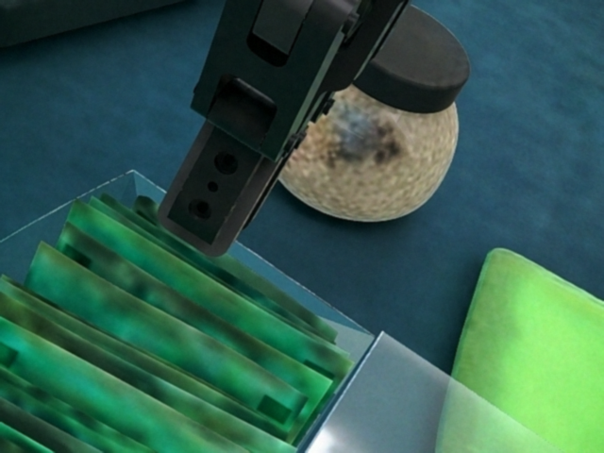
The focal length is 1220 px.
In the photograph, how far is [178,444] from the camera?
1.083 ft

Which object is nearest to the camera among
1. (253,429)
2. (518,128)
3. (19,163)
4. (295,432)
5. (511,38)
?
(253,429)

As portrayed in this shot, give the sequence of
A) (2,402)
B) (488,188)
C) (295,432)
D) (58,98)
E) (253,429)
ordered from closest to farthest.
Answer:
(2,402) < (253,429) < (295,432) < (58,98) < (488,188)

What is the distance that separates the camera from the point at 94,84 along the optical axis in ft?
1.83

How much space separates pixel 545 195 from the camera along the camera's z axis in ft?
2.12

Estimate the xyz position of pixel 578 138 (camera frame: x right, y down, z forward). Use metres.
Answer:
(0.160, -0.051, 0.704)

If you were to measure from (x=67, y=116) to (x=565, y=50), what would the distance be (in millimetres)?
369

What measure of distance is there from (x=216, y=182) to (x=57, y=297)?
0.08 meters

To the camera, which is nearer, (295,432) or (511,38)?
(295,432)

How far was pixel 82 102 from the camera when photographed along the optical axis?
546 mm

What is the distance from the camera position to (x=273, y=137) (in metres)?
0.28

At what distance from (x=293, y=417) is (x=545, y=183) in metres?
0.33

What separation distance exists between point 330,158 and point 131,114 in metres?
0.10

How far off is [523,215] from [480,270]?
61 millimetres

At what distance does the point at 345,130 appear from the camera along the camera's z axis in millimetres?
520

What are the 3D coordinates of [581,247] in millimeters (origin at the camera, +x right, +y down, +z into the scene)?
(144, 11, 625)

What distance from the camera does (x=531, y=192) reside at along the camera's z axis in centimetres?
64.2

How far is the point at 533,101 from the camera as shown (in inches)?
28.06

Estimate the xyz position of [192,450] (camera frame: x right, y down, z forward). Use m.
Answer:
(-0.030, 0.061, 0.330)

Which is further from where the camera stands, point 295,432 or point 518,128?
point 518,128

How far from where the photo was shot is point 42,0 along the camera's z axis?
53.0 cm

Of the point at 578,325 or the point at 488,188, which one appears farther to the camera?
the point at 488,188

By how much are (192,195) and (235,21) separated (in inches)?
2.80
